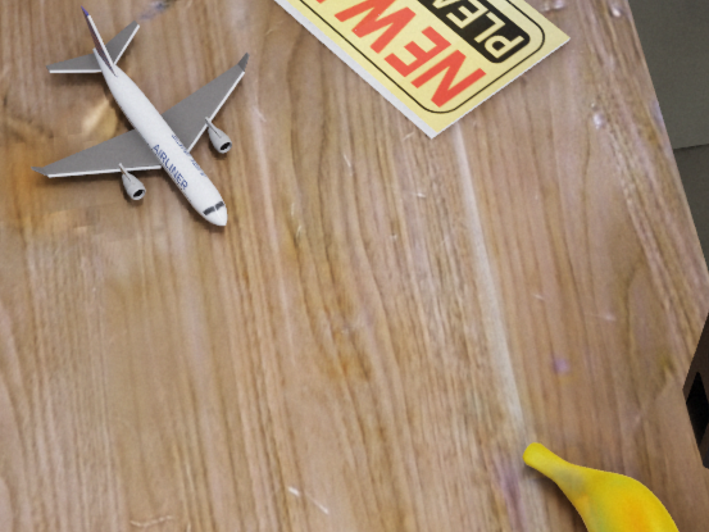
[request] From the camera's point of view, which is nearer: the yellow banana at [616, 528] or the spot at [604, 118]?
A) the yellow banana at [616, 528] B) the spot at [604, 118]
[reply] A
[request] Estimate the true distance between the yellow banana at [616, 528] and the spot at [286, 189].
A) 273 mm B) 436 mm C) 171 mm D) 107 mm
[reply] A
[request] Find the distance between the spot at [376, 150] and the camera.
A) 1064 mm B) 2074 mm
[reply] A
